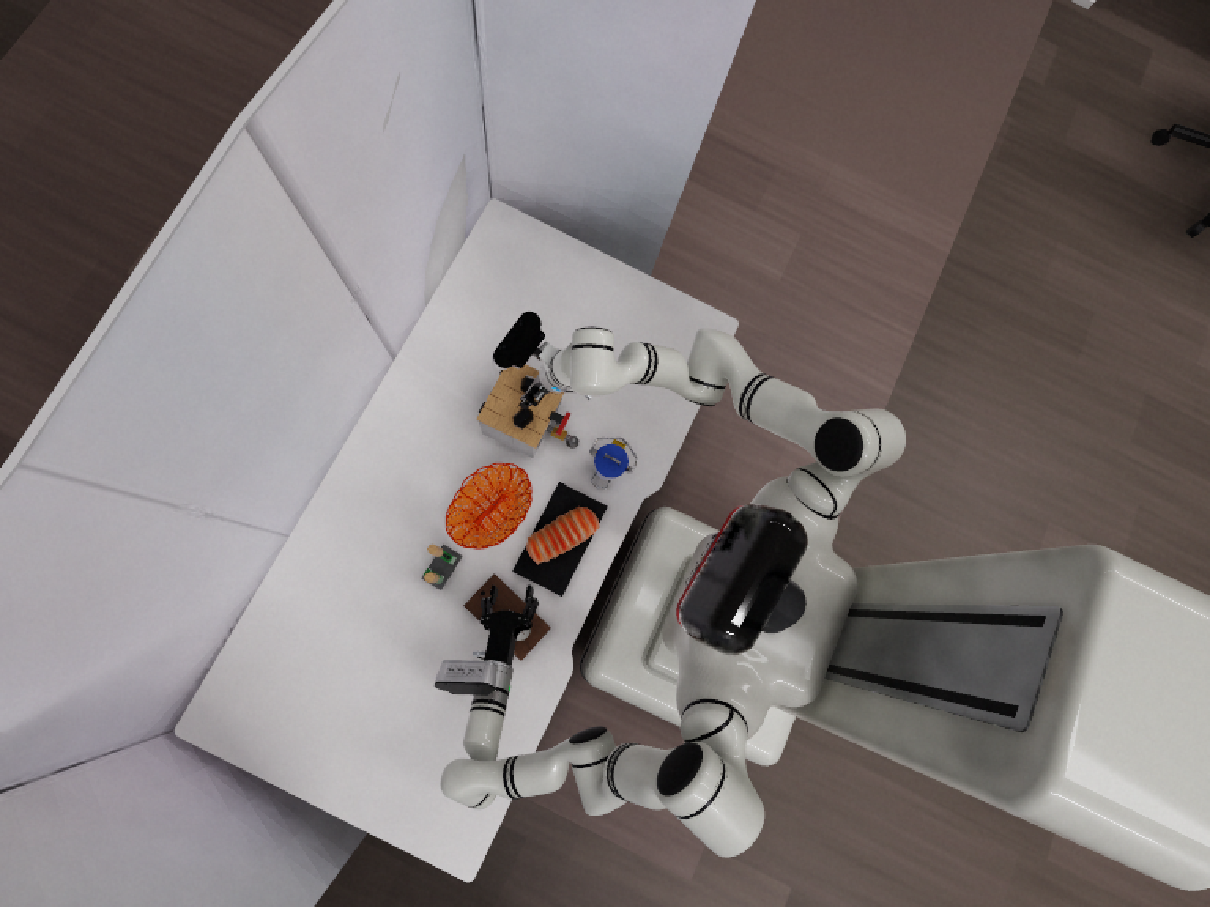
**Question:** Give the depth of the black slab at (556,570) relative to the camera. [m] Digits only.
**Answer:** 1.4

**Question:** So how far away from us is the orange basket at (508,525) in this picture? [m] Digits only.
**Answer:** 1.4

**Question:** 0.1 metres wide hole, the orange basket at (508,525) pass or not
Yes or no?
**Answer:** no

